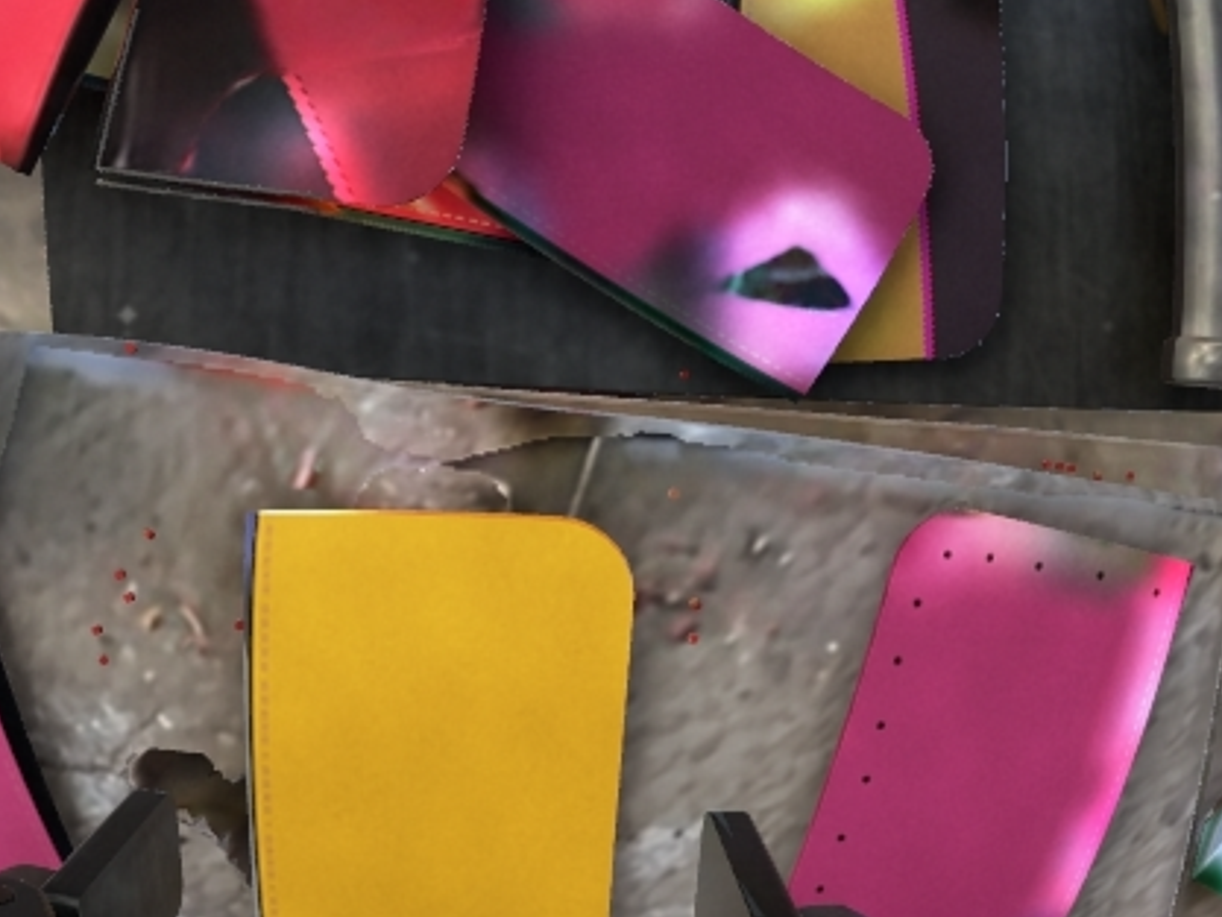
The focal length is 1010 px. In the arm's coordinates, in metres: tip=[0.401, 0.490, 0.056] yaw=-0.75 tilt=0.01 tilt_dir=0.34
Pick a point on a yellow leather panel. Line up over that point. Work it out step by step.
Yellow leather panel: pixel (446, 789)
Where the gripper would land: (450, 772)
Offset right in the image ≈ -0.001 m
Offset up in the image ≈ -0.004 m
Image right, in the arm's axes = (cos(yaw), sin(yaw)) = (cos(-0.75), sin(-0.75)) = (0.732, -0.682)
Image up, in the arm's axes = (-sin(yaw), cos(yaw)) = (0.682, 0.732)
Move = offset right × image right + offset up × image up = -0.001 × (0.732, -0.682) + (-0.004) × (0.682, 0.732) = (-0.003, -0.002) m
Target = tip + move = (0.401, 0.490) + (-0.003, -0.002) = (0.398, 0.488) m
Length of the move = √((-0.003)² + (-0.002)²) = 0.004 m
Lined up before the move (within 0.02 m)? 0.004 < 0.02, so yes
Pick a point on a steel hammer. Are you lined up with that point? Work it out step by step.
Steel hammer: pixel (1208, 162)
Where the gripper would land: (450, 772)
Offset right in the image ≈ 0.185 m
Offset up in the image ≈ 0.129 m
Image right, in the arm's axes = (cos(yaw), sin(yaw)) = (cos(-0.75), sin(-0.75)) = (0.732, -0.682)
Image up, in the arm's axes = (-sin(yaw), cos(yaw)) = (0.682, 0.732)
Move = offset right × image right + offset up × image up = 0.185 × (0.732, -0.682) + 0.129 × (0.682, 0.732) = (0.223, -0.032) m
Target = tip + move = (0.401, 0.490) + (0.223, -0.032) = (0.624, 0.458) m
Length of the move = √(0.223² + (-0.032)²) = 0.225 m
Lined up (within 0.02 m)? 0.225 ≥ 0.02, so no
